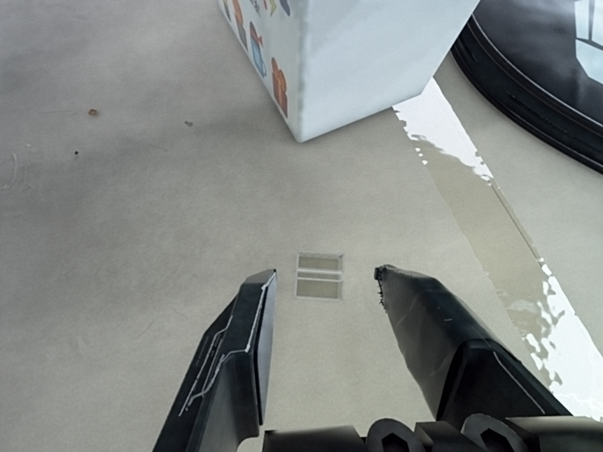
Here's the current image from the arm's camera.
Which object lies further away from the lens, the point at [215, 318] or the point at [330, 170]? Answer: The point at [330, 170]
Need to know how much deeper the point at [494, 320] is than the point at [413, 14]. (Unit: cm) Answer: 2.5 cm
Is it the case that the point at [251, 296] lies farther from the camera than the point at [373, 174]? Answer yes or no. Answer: No
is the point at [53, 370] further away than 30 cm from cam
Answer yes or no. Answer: No
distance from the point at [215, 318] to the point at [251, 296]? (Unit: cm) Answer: 9.7 cm
